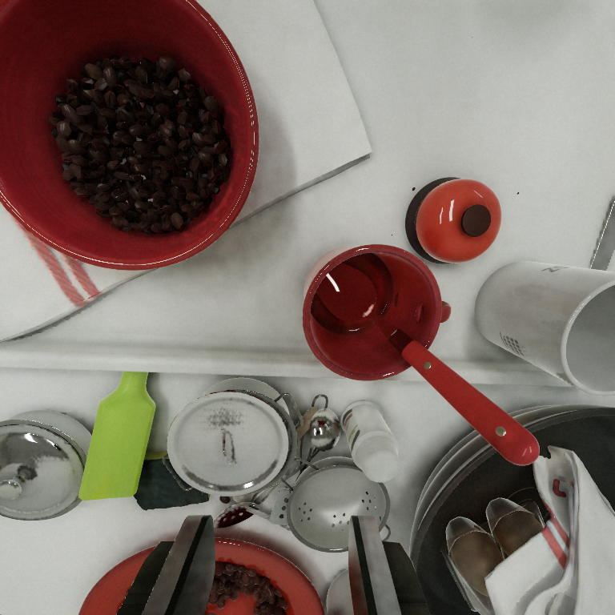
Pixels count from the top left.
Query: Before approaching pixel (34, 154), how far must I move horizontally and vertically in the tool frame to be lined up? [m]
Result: 0.172m to the left and 0.140m up
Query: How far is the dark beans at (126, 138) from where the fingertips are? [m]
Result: 0.252m
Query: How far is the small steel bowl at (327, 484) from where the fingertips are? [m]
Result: 0.259m
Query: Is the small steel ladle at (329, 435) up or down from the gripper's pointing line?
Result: down
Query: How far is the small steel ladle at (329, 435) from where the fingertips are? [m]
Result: 0.205m
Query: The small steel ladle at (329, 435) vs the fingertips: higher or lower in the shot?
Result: higher
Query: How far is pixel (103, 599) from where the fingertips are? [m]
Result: 0.373m
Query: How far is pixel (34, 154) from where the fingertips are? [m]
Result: 0.267m
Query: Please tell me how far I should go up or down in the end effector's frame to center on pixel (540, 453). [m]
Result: 0.137m down
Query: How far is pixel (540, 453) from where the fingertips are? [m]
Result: 0.367m
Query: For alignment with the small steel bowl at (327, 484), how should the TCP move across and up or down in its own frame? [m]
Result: 0.028m to the right and 0.157m down
